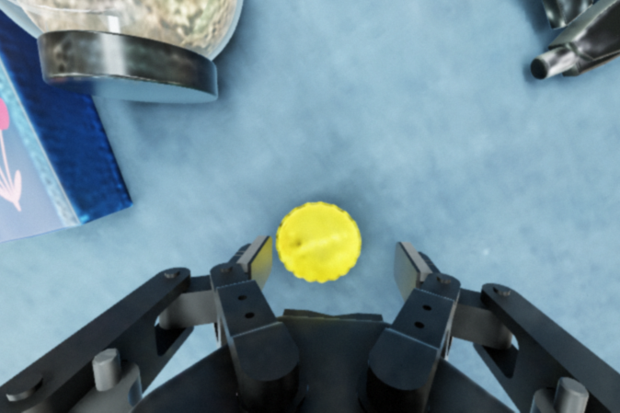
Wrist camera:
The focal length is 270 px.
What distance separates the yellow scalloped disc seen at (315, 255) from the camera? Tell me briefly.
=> About 170 mm.
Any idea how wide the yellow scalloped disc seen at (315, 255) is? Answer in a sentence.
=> It's about 49 mm across.
